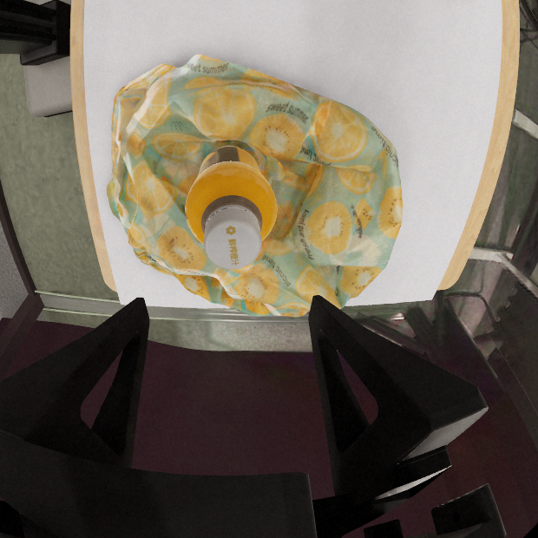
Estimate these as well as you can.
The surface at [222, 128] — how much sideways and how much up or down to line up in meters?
Relative to where the gripper currently aims, the surface at [222, 128] lies 0.004 metres left and 0.056 metres up.
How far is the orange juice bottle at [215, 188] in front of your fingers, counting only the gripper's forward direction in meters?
The orange juice bottle at [215, 188] lies ahead of the gripper tips, along the gripper axis, by 0.070 metres.
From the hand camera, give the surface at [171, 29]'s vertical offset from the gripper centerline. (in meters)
Viewed through the wrist-mounted camera, the surface at [171, 29] is displaced vertically from the gripper's boresight by 0.148 metres up.
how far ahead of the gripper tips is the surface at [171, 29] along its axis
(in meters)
Measured along the approach axis, the fingertips are short of the surface at [171, 29] by 0.198 metres.
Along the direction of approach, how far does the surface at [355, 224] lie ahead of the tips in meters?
The axial distance from the jaws to the surface at [355, 224] is 0.133 metres.
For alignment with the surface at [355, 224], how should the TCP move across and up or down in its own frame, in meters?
To center the surface at [355, 224] on the tool axis, the gripper moves 0.116 metres right and 0.028 metres down.
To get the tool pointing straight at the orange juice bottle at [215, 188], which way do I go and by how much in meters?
Aligning the claw with the orange juice bottle at [215, 188] in the end effector's frame takes 0.007 metres left and 0.027 metres up.
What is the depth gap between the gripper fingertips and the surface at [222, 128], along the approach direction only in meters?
The along-axis distance from the fingertips to the surface at [222, 128] works out to 0.112 metres.
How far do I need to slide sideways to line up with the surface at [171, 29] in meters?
For the fingers to line up with the surface at [171, 29], the hand should shift 0.053 metres left.
